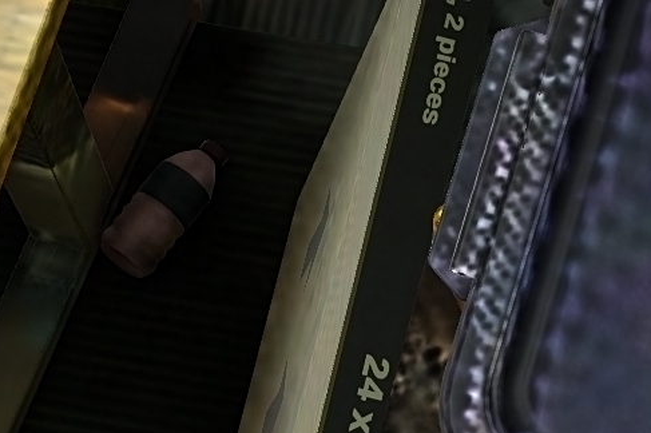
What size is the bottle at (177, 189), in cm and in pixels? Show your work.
True span ≈ 14.9 cm
Endpoints: (116, 265), (216, 143)
Apparent span = √((216 - 116)² + (265 - 143)²) = 158 px
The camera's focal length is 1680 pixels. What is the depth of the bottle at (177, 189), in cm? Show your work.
Distance = focal length · true span / apparent span = 1680 · 14.9 / 158 = 158.4 cm
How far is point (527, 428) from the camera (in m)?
0.65
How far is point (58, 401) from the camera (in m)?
1.55
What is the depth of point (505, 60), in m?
0.66
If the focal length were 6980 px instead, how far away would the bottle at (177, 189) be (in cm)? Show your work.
Distance = focal length · true span / apparent span = 6980 · 14.9 / 158 = 658.2 cm
